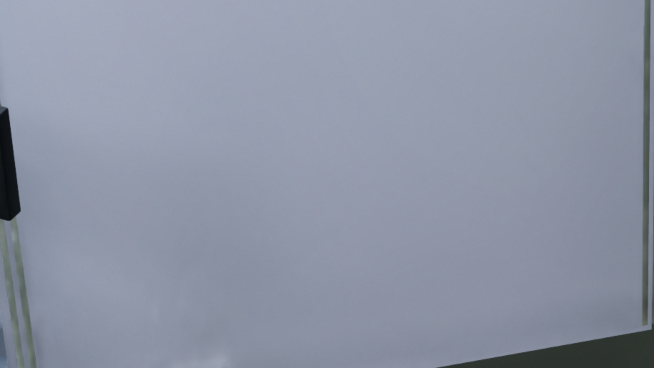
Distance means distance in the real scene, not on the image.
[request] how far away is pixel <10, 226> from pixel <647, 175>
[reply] ~1.0 m
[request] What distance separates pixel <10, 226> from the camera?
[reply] ~3.5 m
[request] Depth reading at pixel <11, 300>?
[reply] ~3.6 m
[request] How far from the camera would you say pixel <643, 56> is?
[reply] ~3.7 m
